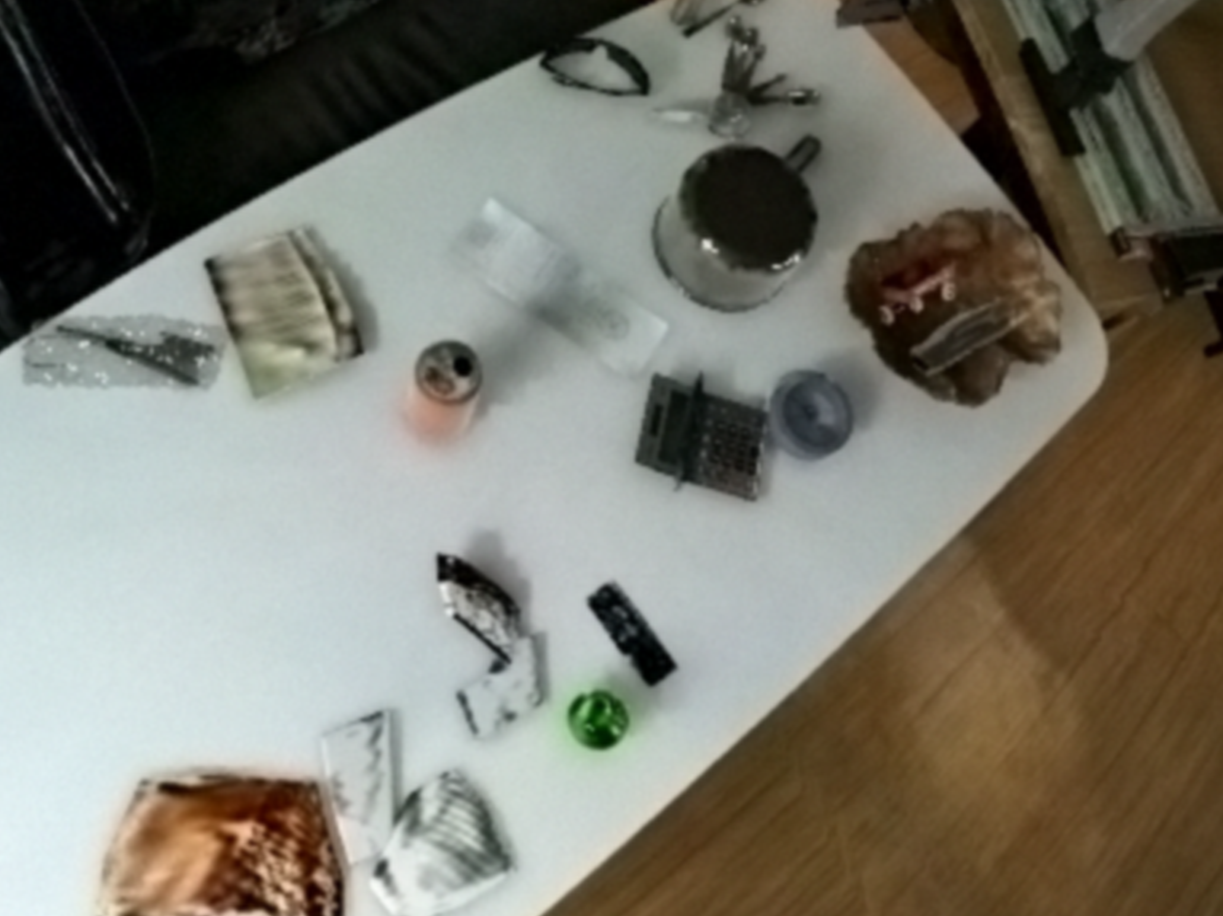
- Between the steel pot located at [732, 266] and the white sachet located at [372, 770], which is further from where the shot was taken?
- The steel pot
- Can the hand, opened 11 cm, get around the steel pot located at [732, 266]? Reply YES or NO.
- NO
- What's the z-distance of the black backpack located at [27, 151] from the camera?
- 94.7 cm
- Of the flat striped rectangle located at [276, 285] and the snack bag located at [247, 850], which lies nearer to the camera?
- The snack bag
